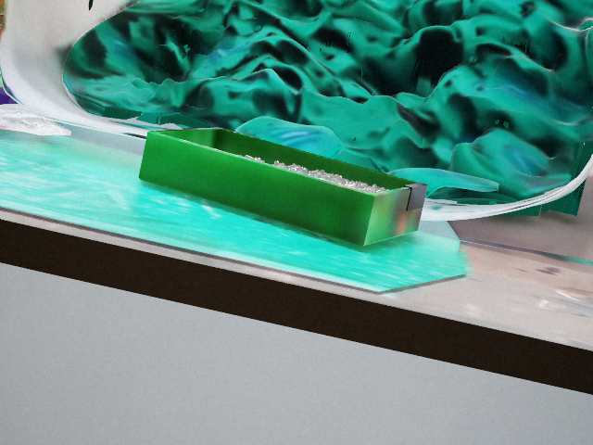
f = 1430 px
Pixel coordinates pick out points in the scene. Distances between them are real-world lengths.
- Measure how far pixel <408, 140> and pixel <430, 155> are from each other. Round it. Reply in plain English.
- ~2 centimetres
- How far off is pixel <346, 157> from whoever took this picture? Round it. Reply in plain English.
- 92 centimetres from the camera.
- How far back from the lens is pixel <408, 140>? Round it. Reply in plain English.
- I'd say 94 centimetres.
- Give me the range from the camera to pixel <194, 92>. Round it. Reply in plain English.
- The camera is 98 centimetres from pixel <194, 92>.
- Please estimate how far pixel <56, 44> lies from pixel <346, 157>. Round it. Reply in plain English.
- They're about 21 centimetres apart.
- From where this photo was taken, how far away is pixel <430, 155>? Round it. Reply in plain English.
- Around 95 centimetres.
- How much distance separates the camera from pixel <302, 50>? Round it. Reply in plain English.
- About 100 centimetres.
